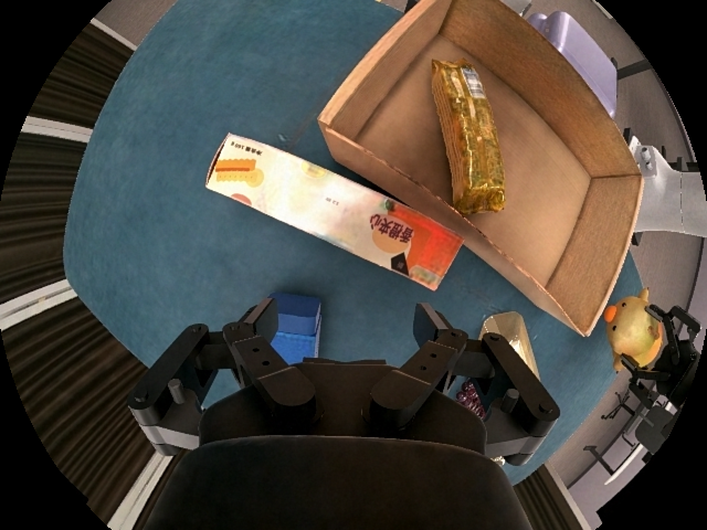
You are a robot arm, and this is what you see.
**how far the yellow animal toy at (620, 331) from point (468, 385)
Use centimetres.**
25.4 centimetres

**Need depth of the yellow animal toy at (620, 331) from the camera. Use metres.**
0.195 metres

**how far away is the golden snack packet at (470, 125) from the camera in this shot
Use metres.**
0.202 metres

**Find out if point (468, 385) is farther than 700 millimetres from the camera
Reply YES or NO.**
NO

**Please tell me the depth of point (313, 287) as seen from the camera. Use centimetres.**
29.0 centimetres

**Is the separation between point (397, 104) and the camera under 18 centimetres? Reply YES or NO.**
NO

